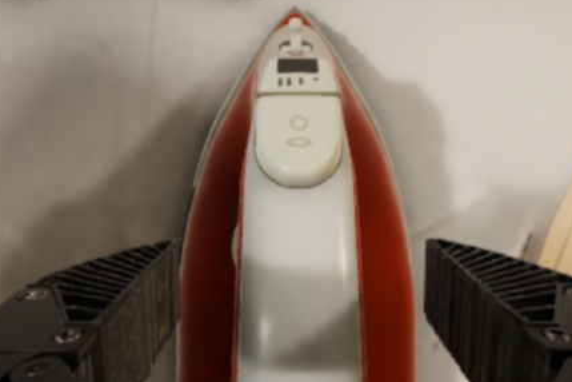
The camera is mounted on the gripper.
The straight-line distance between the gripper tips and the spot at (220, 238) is two inches.
